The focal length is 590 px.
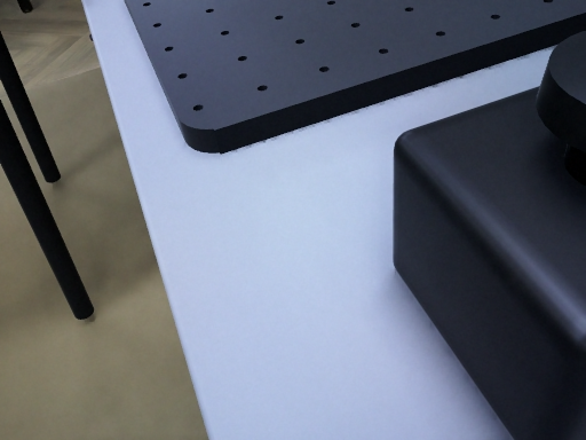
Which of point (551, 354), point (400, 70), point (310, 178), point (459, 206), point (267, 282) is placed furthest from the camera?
point (400, 70)

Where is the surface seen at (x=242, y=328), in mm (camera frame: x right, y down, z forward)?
(-16, 35, 191)

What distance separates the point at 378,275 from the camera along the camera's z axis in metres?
0.200

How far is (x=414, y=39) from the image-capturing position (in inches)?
11.15

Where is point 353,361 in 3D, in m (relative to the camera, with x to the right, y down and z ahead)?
(0.018, 0.043, 0.178)

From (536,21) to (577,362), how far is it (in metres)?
0.218

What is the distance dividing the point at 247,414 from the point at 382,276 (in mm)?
64

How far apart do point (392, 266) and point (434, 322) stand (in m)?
0.031

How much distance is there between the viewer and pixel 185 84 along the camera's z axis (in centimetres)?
27.8

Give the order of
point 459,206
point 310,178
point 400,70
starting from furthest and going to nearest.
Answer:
1. point 400,70
2. point 310,178
3. point 459,206

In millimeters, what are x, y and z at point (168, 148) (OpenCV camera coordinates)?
(-56, -32, 266)

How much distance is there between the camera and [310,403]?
0.556 ft

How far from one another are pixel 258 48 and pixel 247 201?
0.098m

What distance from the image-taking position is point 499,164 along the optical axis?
0.146 meters

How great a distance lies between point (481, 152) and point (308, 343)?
7.8cm

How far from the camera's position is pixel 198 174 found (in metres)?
0.250

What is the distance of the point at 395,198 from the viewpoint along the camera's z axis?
6.81 inches

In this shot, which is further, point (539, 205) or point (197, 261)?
point (197, 261)

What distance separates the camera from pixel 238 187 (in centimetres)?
24.1

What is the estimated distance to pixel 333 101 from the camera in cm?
26.2

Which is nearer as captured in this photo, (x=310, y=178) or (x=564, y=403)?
(x=564, y=403)

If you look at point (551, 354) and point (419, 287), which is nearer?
point (551, 354)

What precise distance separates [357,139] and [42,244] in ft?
2.948
